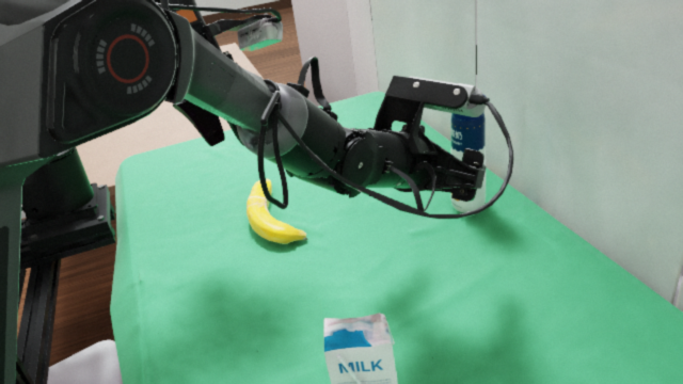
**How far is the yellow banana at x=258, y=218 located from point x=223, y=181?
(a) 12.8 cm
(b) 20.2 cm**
b

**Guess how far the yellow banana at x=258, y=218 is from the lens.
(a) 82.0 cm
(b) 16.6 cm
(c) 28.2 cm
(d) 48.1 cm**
a

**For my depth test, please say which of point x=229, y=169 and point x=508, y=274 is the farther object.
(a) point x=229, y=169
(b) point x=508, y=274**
a

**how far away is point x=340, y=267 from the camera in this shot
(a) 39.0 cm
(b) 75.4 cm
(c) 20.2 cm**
b

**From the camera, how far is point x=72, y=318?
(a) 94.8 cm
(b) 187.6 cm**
b

